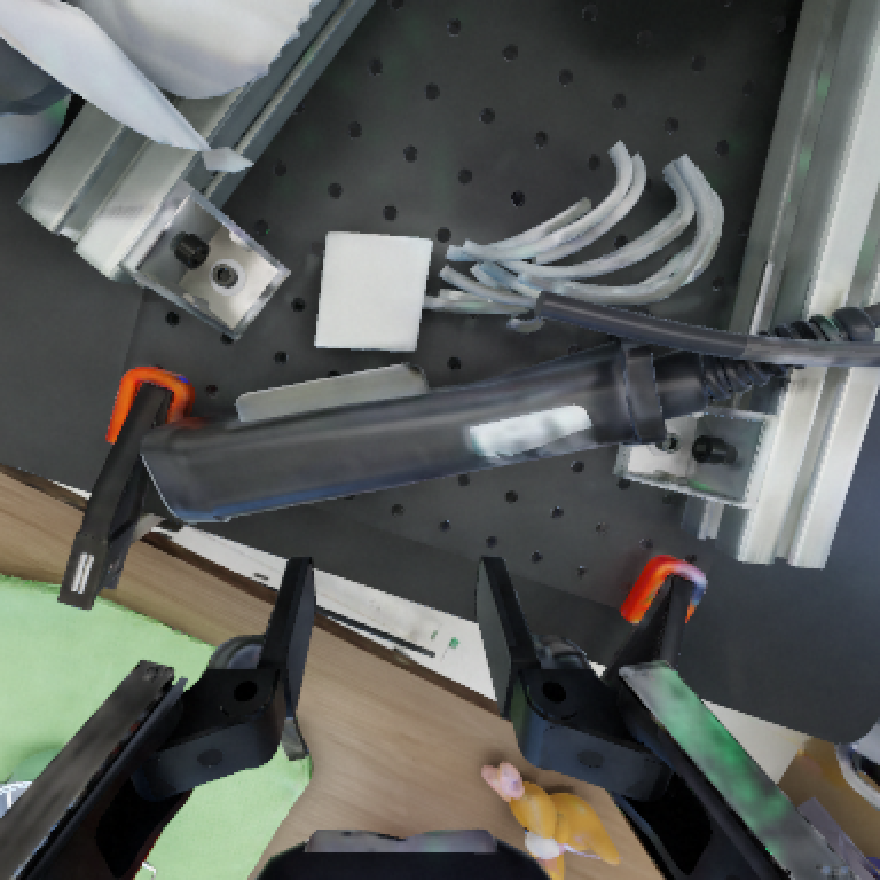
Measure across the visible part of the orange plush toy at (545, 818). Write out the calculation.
Real span ~ 4.3 cm
Endpoints: (525, 831), (580, 797)
Span in pixels = sqrt((580 - 525)**2 + (831 - 797)**2) = 65 px
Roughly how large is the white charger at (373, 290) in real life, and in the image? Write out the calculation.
Real span ~ 4.5 cm
Endpoints: (367, 350), (379, 236)
Span in pixels = sqrt((379 - 367)**2 + (350 - 236)**2) = 115 px
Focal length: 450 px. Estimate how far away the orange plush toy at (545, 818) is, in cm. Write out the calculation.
Depth = focal length * real span / span in pixels = 450 * 4.3 / 65 = 29.8 cm
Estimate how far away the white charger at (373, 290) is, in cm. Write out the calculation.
Depth = focal length * real span / span in pixels = 450 * 4.5 / 115 = 17.6 cm
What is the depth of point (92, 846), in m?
0.076
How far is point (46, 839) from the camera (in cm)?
6.8
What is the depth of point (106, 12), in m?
0.119
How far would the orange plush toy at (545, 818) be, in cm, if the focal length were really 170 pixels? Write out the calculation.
Depth = focal length * real span / span in pixels = 170 * 4.3 / 65 = 11.2 cm
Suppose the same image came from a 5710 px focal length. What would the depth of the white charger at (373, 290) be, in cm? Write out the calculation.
Depth = focal length * real span / span in pixels = 5710 * 4.5 / 115 = 223.4 cm
